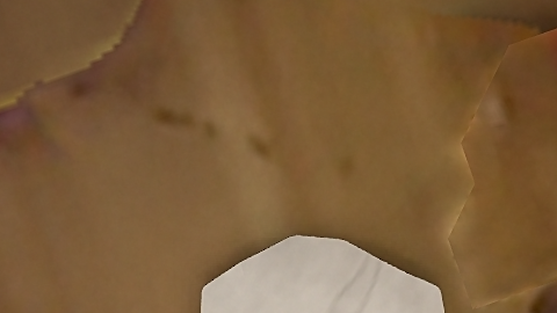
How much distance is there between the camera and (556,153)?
0.17 metres

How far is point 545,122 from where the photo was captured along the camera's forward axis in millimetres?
175

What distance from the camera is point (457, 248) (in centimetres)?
18.7

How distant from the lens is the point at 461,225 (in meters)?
0.19

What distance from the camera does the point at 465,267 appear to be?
18.6 cm

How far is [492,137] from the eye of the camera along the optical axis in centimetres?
18.1

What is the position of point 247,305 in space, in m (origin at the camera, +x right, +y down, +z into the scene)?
(-0.004, 0.020, 0.186)

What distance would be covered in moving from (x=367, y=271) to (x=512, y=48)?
1.44 inches

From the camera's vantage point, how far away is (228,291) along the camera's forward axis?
18.6cm

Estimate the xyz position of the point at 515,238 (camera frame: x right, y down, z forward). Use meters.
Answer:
(0.031, 0.011, 0.178)

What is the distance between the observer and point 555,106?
17.6cm

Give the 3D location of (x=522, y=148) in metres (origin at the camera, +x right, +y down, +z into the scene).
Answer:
(0.032, -0.001, 0.178)

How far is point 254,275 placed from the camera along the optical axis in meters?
0.19
